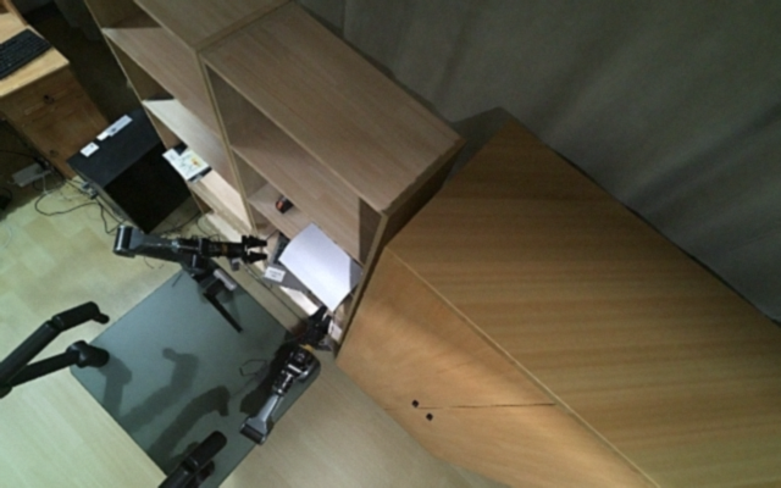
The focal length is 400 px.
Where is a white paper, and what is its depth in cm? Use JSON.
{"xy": [339, 271], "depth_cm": 149.3}
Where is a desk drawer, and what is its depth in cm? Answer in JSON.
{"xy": [64, 81], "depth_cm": 213.8}
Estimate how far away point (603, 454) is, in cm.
68.8
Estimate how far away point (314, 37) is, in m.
1.013
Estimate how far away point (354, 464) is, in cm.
225.0
